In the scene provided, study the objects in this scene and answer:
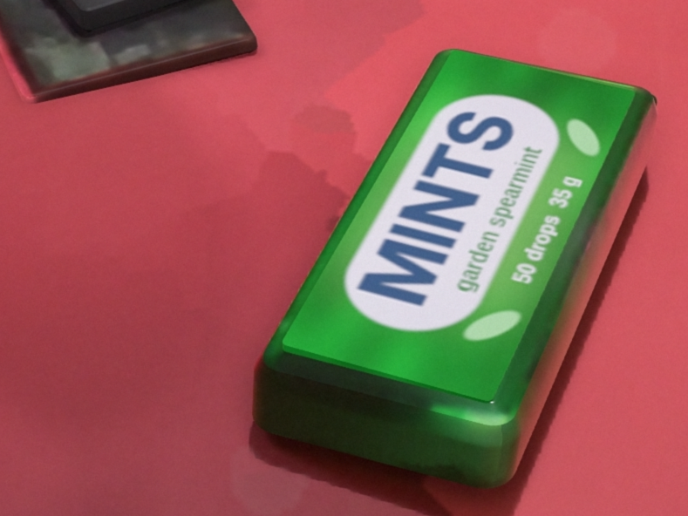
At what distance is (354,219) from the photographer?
34.3 cm

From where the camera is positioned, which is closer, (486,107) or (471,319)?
(471,319)

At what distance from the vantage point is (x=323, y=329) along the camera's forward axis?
324mm

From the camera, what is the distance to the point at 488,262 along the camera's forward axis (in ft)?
1.10

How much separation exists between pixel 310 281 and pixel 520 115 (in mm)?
53

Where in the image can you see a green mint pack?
(466, 252)

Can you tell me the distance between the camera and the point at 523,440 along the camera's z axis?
12.62 inches

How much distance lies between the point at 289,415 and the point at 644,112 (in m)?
0.09

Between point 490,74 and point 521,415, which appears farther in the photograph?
point 490,74

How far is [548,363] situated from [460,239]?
0.089 feet

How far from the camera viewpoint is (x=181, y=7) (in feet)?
1.35

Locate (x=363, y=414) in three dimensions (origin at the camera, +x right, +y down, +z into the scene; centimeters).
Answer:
(0.3, 2.3, 31.8)

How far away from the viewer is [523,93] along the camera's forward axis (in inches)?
14.49

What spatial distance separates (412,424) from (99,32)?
0.12 metres

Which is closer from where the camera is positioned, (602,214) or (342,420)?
(342,420)

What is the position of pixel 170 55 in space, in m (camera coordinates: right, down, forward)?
(-0.033, -0.038, 0.399)

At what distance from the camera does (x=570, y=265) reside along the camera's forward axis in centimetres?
33.7

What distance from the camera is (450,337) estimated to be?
0.32 metres
